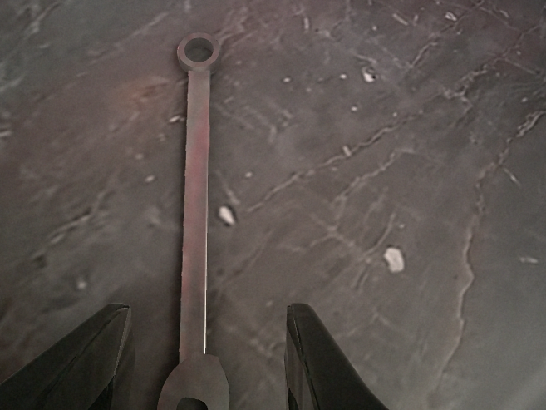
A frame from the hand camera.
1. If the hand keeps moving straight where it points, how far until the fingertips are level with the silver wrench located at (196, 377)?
2.5 centimetres
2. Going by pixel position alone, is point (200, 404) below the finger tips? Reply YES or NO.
YES
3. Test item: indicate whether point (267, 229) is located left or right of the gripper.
right
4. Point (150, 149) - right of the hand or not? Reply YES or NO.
NO
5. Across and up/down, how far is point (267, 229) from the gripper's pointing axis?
right: 1.6 centimetres, down: 1.4 centimetres
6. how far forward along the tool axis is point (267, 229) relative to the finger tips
6.3 centimetres
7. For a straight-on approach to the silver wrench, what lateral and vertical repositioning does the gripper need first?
left: 0.6 centimetres, down: 4.2 centimetres
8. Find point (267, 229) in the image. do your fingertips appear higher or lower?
lower
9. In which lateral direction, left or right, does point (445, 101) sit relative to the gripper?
right
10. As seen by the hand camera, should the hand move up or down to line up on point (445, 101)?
up
